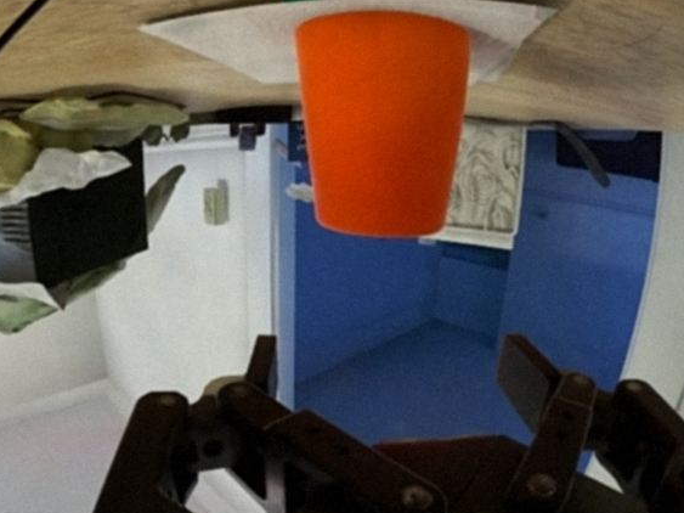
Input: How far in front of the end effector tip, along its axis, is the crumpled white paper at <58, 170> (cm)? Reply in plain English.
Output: In the gripper's forward direction, the gap from the tips to the crumpled white paper at <58, 170> measures 17.5 cm.
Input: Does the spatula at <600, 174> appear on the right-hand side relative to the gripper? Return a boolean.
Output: True
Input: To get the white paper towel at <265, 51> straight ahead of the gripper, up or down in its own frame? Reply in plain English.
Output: To aim directly at the white paper towel at <265, 51>, the end effector must shift, in its own frame, up.
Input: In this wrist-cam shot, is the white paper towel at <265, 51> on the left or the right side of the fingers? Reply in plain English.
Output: To center on the white paper towel at <265, 51>, the arm must translate left.
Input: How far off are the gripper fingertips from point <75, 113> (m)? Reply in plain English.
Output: Measured from the fingertips, point <75, 113> is 0.274 m away.
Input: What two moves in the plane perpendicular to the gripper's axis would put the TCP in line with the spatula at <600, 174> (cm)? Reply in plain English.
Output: In the end effector's frame, pointing the fingers straight at the spatula at <600, 174> calls for a shift of 30.8 cm to the right and 7.4 cm up.
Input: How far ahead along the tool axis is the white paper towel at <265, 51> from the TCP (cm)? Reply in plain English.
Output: Projected onto the approach axis, the distance from the fingertips to the white paper towel at <265, 51> comes to 7.4 cm.
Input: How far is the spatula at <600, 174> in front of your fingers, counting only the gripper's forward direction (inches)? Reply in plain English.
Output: Along the gripper's pointing direction, the spatula at <600, 174> lies ahead of the fingertips by 11.1 in.
